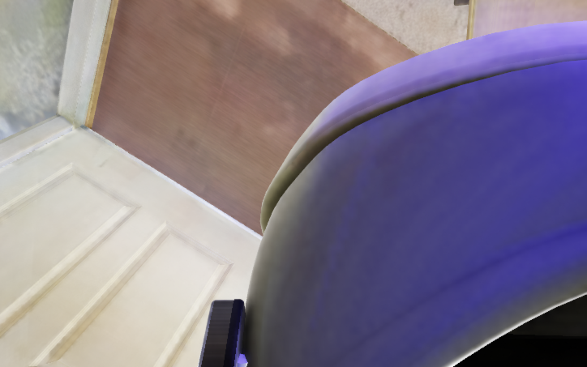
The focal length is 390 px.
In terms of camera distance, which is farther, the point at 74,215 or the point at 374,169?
the point at 74,215

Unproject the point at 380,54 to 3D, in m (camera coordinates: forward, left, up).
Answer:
(1.169, -0.261, 0.386)

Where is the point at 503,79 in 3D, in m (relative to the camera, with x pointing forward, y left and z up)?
(0.084, -0.045, 0.022)

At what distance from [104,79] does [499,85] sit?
165.6 cm

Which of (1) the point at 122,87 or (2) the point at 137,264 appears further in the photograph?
(1) the point at 122,87

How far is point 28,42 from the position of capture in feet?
5.11

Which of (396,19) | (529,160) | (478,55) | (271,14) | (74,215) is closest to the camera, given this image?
(529,160)

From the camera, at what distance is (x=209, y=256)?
1435 millimetres

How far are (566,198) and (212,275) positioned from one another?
138.6 cm

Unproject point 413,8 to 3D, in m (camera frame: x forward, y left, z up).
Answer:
(1.076, -0.332, 0.483)

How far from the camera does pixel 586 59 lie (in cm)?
8.1

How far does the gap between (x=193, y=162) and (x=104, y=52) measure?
508 mm

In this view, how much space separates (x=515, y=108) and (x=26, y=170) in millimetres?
1557

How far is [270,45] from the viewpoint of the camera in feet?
4.10

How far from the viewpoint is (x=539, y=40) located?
0.298 ft

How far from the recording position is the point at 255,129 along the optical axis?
1.42m

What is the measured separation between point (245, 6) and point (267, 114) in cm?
35.5

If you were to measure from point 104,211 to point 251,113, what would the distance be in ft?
2.01

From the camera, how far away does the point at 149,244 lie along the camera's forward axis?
1.35 metres

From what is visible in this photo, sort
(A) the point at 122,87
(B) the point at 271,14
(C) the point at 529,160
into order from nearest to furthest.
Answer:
(C) the point at 529,160 → (B) the point at 271,14 → (A) the point at 122,87

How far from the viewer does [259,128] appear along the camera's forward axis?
1.42m

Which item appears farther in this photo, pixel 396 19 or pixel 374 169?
pixel 396 19

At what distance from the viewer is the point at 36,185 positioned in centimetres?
129.5
